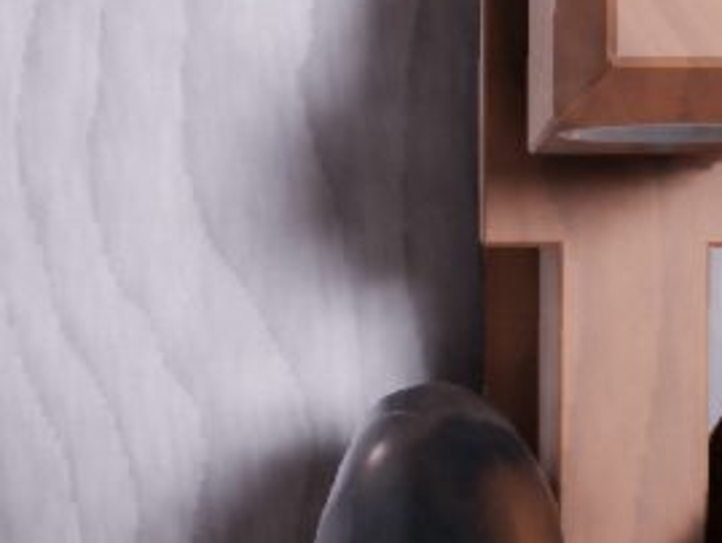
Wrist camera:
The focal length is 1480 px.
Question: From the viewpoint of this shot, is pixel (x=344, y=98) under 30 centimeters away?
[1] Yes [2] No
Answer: 1

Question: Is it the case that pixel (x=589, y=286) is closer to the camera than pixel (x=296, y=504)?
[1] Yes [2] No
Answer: 1

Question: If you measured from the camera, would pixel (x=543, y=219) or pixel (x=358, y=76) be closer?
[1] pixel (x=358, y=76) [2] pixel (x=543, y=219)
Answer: 2

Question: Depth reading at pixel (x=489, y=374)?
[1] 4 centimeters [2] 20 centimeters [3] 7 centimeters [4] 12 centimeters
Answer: 4

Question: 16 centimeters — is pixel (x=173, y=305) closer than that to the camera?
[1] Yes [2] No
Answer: 1

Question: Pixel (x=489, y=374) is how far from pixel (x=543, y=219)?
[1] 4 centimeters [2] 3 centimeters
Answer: 2

